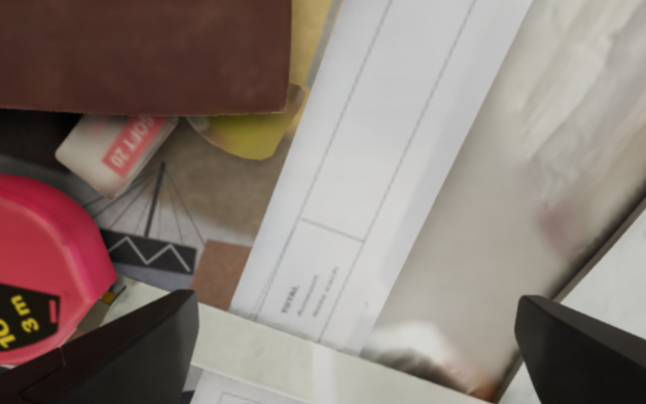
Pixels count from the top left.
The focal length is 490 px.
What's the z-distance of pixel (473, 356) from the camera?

In this image, the depth of pixel (473, 356) is roughly 185 mm.

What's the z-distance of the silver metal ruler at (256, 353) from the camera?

In this image, the depth of the silver metal ruler at (256, 353) is roughly 167 mm.

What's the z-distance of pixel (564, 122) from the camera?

In this image, the depth of pixel (564, 122) is roughly 156 mm.

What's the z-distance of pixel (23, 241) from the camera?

In this image, the depth of pixel (23, 241) is roughly 133 mm.

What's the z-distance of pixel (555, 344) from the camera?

In this image, the depth of pixel (555, 344) is roughly 92 mm.

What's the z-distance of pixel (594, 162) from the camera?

In this image, the depth of pixel (594, 162) is roughly 164 mm.

